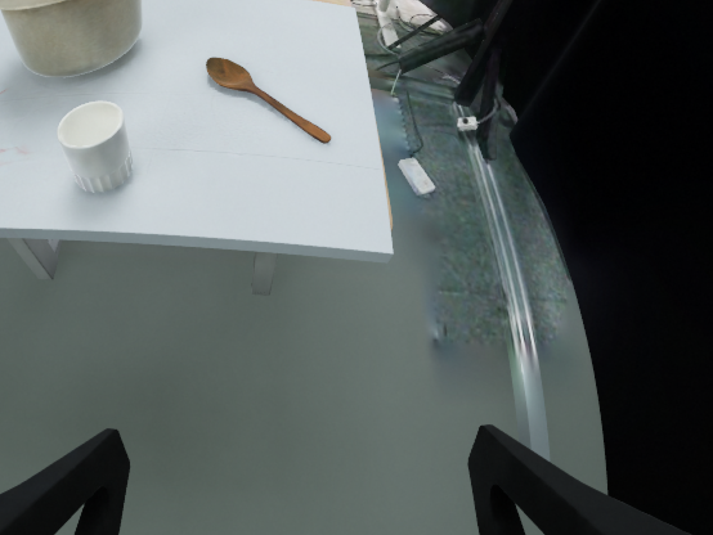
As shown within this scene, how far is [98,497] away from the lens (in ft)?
0.244

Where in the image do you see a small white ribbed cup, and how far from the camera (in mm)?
[102, 130], 347 mm

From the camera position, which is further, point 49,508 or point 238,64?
point 238,64

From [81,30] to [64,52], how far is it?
0.035 metres

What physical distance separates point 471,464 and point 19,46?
584mm

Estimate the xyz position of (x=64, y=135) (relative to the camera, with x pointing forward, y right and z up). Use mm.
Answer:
(307, -259, 127)

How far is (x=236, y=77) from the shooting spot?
464mm

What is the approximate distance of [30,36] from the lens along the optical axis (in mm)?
326

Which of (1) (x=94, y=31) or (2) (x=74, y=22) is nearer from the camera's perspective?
(2) (x=74, y=22)

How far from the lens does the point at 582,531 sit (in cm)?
5.2

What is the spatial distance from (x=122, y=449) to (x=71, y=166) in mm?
331

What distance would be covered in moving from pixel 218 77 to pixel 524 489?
510 mm

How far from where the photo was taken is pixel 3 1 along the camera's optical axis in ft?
0.891

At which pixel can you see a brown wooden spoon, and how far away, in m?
(229,76), 0.464 m

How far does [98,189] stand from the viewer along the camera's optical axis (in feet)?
1.121

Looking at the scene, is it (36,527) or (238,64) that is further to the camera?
(238,64)

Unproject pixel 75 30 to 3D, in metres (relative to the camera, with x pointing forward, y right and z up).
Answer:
(0.345, -0.299, 0.275)

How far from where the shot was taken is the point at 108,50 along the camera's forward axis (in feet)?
1.318

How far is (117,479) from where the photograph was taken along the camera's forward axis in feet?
0.268

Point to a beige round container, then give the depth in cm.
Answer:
[76,22], 33.8 cm

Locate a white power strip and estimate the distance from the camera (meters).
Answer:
(412, 165), 1.424 meters
